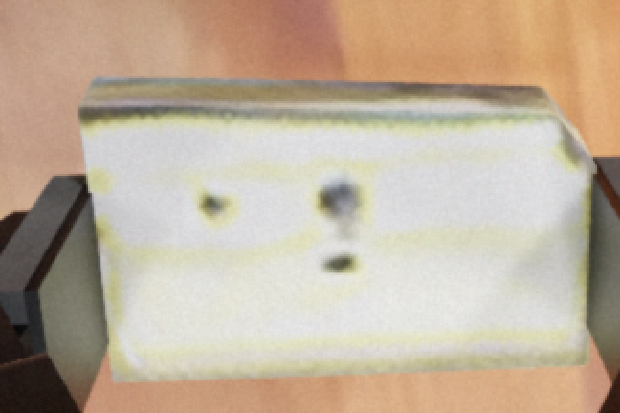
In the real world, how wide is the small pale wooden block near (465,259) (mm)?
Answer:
40mm
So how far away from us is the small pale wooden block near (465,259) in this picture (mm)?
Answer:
145mm
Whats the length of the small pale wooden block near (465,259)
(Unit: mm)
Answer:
65mm
